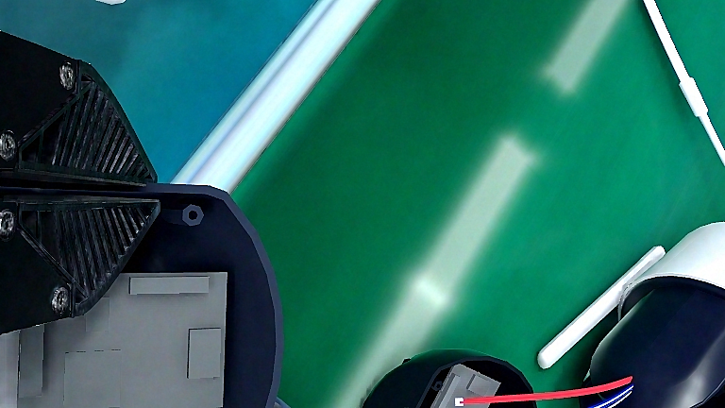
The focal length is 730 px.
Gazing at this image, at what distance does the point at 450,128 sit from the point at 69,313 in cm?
33.6

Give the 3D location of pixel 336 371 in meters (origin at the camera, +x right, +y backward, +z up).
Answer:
(-0.015, -0.413, -0.095)

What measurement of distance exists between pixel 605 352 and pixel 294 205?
0.201 metres

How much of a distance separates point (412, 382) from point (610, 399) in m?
0.107

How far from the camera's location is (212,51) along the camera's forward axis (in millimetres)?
382

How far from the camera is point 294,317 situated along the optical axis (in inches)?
15.83

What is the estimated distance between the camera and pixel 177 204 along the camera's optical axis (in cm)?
20.9

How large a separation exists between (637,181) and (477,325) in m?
0.178

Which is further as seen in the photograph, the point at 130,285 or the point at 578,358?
the point at 578,358

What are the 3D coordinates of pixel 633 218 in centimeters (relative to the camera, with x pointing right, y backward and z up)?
(19.9, -53.4, -1.1)

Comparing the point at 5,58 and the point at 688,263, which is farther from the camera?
the point at 688,263

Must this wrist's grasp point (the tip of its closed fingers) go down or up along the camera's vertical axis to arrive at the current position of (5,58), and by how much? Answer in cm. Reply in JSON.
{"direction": "up", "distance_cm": 2.2}

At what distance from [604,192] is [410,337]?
18.9 cm

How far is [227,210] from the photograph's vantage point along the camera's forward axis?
20.1cm

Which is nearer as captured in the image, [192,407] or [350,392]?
[192,407]

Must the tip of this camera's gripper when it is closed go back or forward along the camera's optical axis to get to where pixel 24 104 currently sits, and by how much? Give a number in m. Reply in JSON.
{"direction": "back", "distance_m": 0.061}

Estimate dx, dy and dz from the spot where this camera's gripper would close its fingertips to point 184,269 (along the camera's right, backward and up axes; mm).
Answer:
(12, -33, -24)

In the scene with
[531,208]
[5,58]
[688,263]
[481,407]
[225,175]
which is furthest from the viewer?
[531,208]

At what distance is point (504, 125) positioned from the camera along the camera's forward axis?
18.91 inches

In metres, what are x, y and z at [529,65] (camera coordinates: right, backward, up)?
(0.113, -0.493, 0.094)

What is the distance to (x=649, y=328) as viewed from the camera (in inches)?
16.58

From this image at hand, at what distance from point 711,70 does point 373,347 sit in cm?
37.0

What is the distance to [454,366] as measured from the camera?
0.392m

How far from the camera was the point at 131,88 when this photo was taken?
0.361 m

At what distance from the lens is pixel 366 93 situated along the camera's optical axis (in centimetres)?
43.2

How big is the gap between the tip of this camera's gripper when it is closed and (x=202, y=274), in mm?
35

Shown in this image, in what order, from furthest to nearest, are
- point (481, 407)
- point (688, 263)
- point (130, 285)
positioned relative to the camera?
point (688, 263) > point (481, 407) > point (130, 285)
